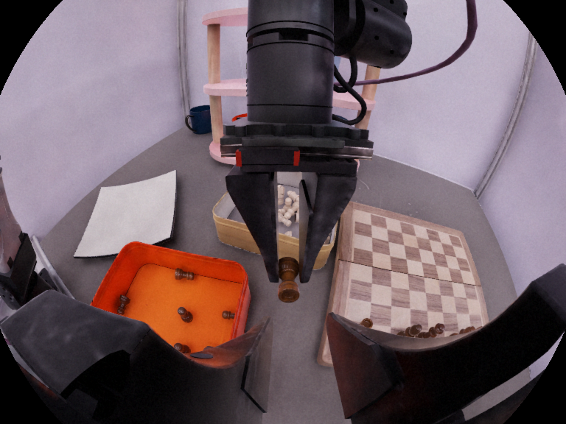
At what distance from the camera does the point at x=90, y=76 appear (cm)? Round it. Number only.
31
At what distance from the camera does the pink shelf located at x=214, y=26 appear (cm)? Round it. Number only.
32
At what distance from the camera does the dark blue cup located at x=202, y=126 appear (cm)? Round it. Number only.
63
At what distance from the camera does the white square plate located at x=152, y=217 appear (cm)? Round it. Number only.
34
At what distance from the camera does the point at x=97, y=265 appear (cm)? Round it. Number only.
26
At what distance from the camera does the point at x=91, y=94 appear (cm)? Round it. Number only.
34
